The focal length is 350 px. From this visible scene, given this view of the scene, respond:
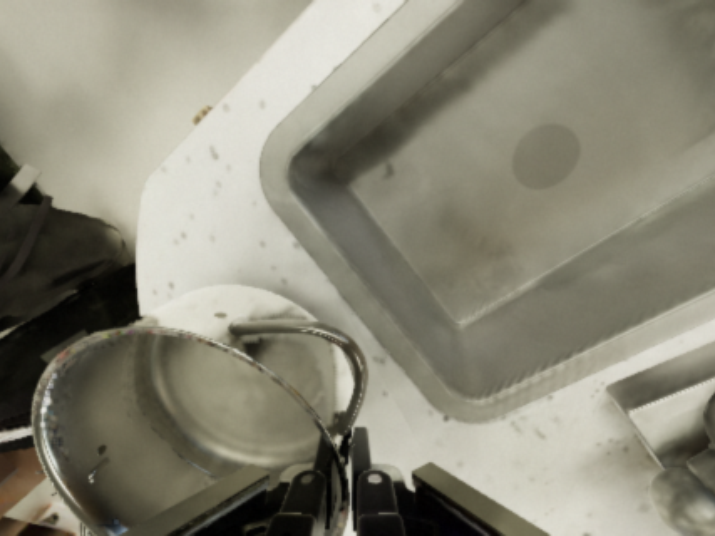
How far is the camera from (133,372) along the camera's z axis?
0.18 metres

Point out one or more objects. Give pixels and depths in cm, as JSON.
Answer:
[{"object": "bag", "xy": [19, 272], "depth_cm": 59.0}]

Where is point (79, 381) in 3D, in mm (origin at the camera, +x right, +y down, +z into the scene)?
(-118, 48, 147)

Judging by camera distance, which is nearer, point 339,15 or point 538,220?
point 339,15

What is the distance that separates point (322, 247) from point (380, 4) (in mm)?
104

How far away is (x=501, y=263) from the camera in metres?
0.23

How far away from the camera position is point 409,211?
0.745ft

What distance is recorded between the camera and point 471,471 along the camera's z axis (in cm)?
20.4

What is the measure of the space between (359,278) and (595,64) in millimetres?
173

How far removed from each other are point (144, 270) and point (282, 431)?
0.12 meters

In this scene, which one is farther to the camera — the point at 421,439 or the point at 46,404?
the point at 421,439

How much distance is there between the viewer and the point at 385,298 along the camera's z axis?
0.604 ft

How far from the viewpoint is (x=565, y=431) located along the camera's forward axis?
0.18m

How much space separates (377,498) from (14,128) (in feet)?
3.76

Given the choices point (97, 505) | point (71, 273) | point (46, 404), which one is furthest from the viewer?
point (71, 273)

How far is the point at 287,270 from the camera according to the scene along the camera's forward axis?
0.596ft

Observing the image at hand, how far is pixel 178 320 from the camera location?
0.408 ft

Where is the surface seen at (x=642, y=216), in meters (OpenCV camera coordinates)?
(0.170, -0.030, 0.205)
